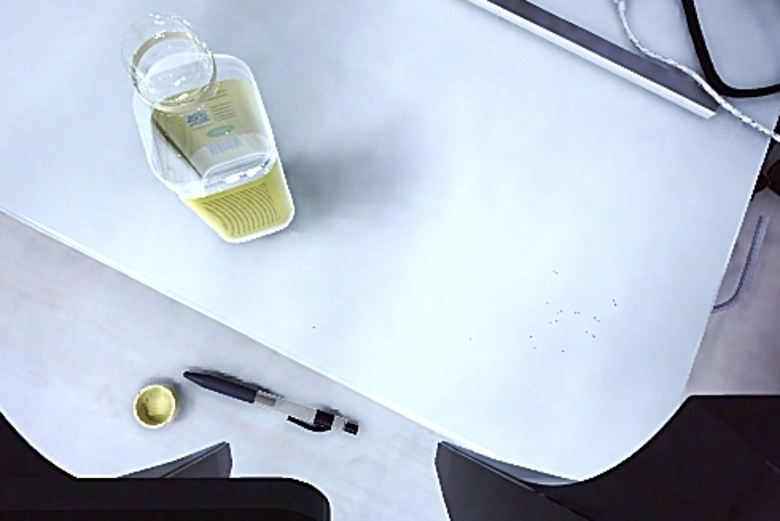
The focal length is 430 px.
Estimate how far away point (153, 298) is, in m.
0.347
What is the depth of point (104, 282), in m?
0.349
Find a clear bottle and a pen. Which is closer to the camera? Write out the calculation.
Clear bottle: pixel (218, 97), depth ~ 16.3 cm
Pen: pixel (245, 392), depth ~ 32.6 cm
Comparison: 16.3 < 32.6
Closer: clear bottle
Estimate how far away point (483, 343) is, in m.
0.292
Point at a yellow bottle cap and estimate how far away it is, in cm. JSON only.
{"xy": [152, 410], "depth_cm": 33.2}
